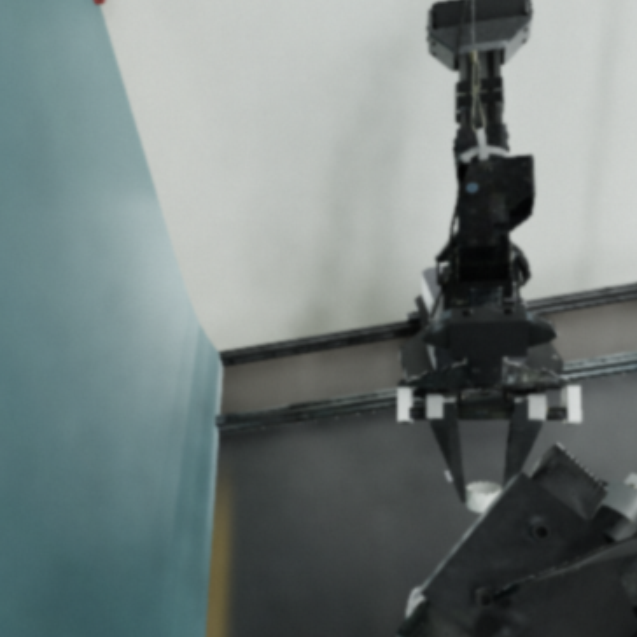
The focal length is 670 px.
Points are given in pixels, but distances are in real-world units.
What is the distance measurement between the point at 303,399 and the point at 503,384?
1.506 ft

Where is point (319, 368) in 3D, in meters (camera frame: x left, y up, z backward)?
(0.000, -0.083, -1.061)

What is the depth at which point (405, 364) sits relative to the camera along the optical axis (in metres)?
0.97

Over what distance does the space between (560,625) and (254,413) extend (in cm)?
75.2

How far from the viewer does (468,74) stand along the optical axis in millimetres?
730

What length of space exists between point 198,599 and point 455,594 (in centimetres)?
53.1

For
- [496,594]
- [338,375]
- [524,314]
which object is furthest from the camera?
[338,375]

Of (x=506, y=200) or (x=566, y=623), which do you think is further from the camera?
(x=506, y=200)

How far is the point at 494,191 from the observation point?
0.64 meters

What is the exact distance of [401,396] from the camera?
61.0 centimetres

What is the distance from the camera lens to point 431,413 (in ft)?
1.95

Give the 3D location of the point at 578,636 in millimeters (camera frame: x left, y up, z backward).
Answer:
(-91, -112, -234)

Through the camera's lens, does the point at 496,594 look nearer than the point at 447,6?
Yes

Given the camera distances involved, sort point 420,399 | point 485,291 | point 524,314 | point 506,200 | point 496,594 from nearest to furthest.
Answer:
point 496,594, point 524,314, point 485,291, point 506,200, point 420,399

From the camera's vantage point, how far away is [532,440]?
0.58 m

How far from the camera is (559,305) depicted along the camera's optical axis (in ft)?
3.57

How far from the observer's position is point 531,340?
51.3 centimetres

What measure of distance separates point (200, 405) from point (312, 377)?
19.8cm

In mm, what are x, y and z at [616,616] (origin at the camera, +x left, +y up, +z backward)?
(-107, -108, -241)

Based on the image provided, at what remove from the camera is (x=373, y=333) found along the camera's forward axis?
1089 mm

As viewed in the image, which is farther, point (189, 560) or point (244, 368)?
point (244, 368)

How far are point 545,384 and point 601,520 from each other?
27.4 cm

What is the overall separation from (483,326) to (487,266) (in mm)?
123
